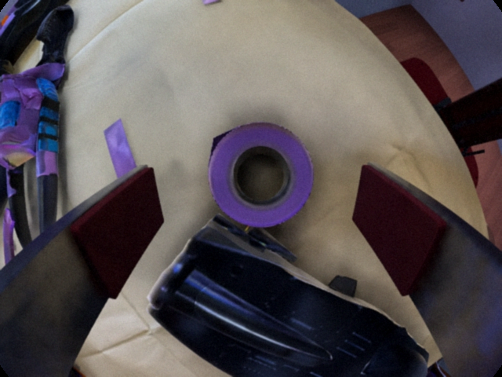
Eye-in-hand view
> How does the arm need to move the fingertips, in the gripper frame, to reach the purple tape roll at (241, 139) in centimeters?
Left: 0.7 cm, up: 1.6 cm and forward: 1.9 cm.
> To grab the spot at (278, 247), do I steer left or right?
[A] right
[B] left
A
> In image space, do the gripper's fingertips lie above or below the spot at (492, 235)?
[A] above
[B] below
A
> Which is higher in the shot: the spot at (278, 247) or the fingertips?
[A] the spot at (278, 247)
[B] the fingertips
B
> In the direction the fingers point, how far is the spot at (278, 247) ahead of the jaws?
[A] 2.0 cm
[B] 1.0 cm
B
